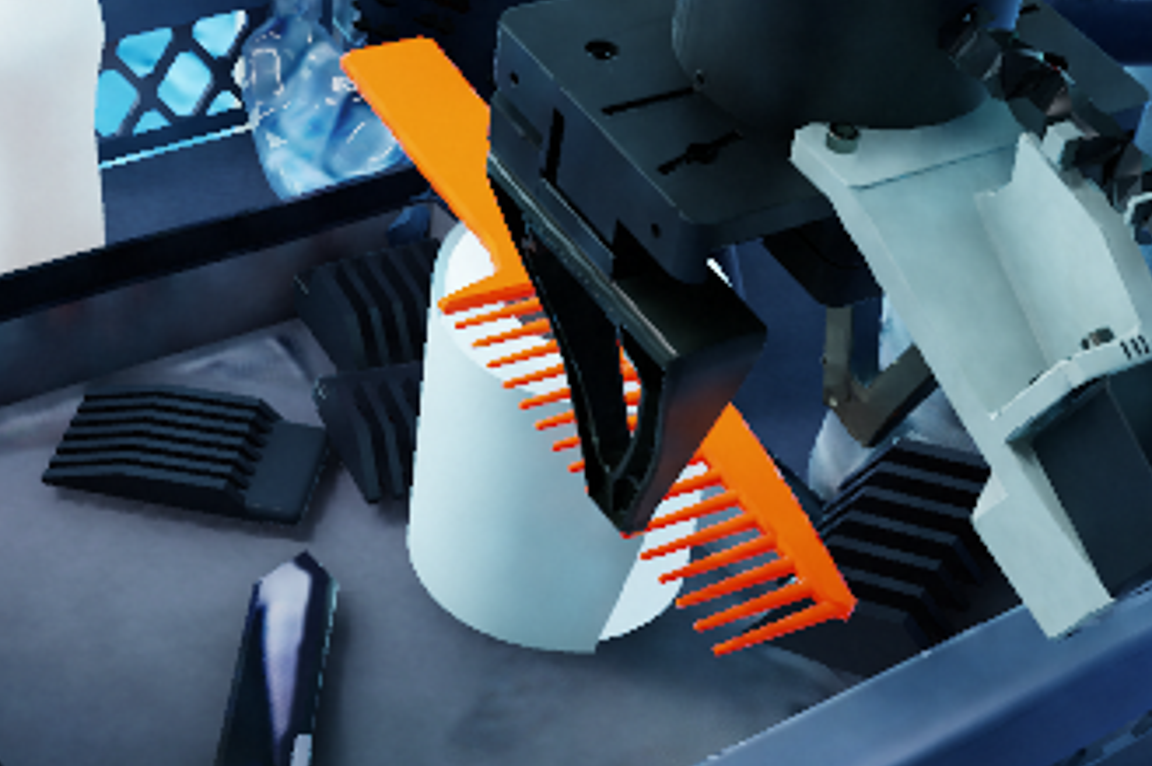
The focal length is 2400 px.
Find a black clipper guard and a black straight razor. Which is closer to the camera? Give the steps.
Black clipper guard: at (159, 431), depth ≈ 58.1 cm
Black straight razor: at (257, 743), depth ≈ 51.3 cm
Comparison: 51.3 < 58.1
Closer to the camera: black straight razor
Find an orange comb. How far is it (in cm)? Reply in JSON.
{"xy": [407, 68], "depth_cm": 57.3}
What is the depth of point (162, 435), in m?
0.581
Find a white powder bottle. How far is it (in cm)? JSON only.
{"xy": [15, 29], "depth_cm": 56.2}
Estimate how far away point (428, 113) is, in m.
0.562
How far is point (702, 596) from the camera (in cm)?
46.8
